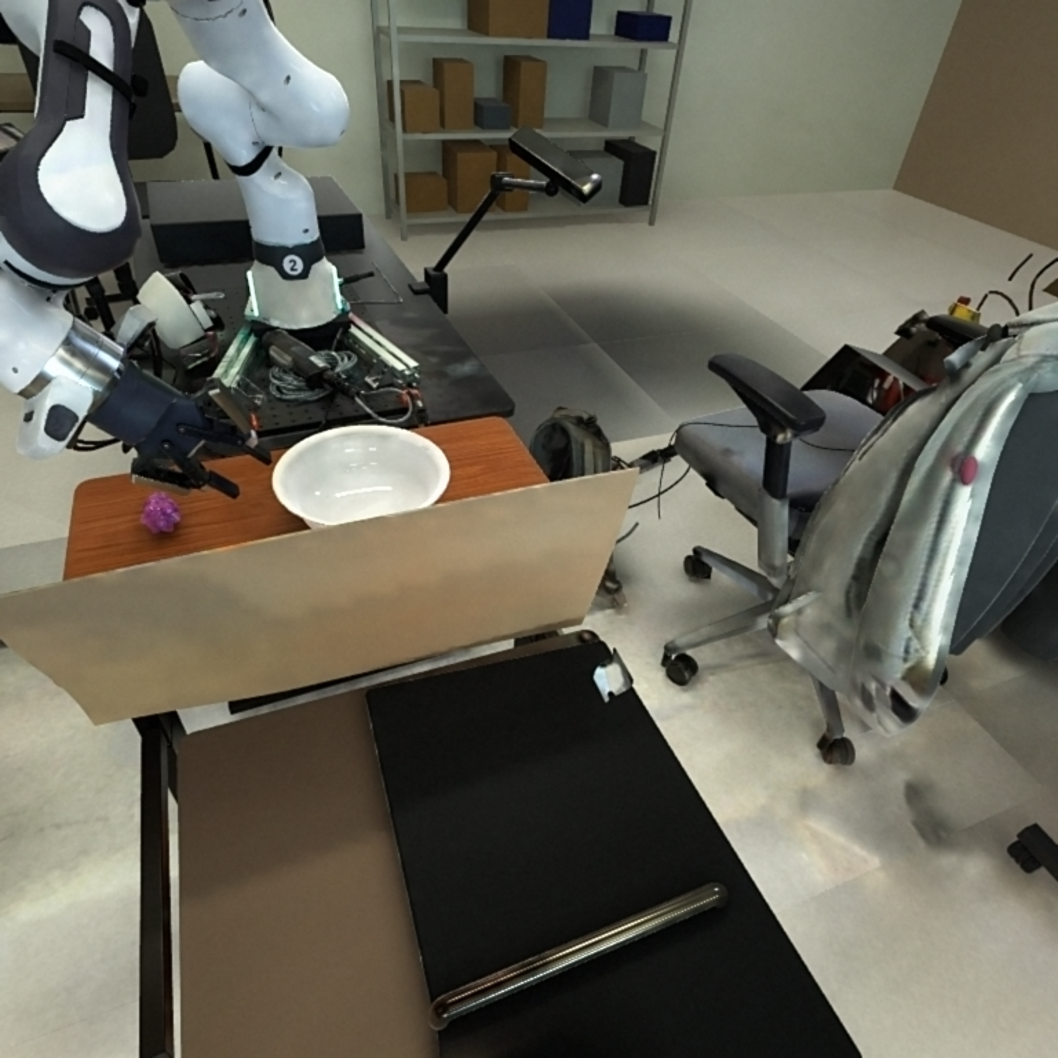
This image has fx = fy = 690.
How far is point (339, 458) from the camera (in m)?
0.900
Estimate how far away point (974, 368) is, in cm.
93.4
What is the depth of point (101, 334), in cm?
64.3
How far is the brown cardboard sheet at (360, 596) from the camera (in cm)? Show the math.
Real span ≈ 59.5 cm
Endpoints: (28, 663), (614, 546)
Span in the image = √((614 − 28)² + (663 − 546)²) = 598 px
Depth = focal length × real span ÷ span in the image = 690 × 59.5 ÷ 598 = 68.7 cm
